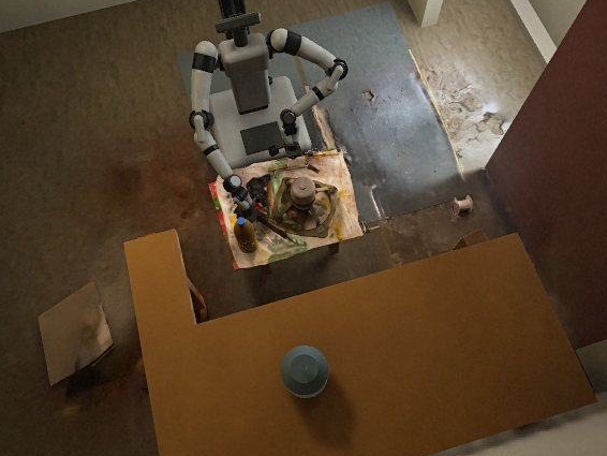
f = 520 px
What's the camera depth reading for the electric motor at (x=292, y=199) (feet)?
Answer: The electric motor at (x=292, y=199) appears at a camera distance of 7.3 feet.
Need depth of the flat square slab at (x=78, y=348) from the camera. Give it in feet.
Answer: In this image, the depth of the flat square slab at (x=78, y=348) is roughly 8.0 feet.
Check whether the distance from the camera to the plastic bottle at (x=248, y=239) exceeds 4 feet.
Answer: yes
